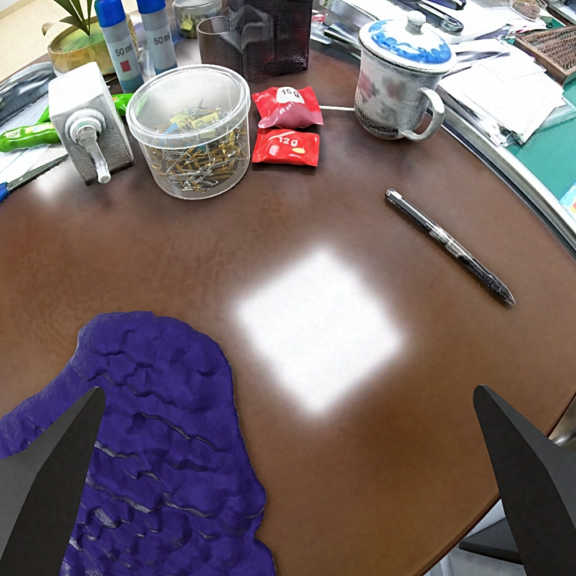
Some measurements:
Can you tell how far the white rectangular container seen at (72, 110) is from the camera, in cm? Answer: Looks like 24 cm.
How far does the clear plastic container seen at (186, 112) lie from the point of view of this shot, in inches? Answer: Somewhere near 10 in.
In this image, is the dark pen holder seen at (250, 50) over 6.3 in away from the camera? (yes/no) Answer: yes
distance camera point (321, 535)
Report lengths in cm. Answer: Estimated at 21 cm.
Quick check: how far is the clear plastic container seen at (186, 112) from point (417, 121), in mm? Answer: The distance is about 211 mm.
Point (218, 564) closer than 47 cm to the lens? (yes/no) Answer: yes
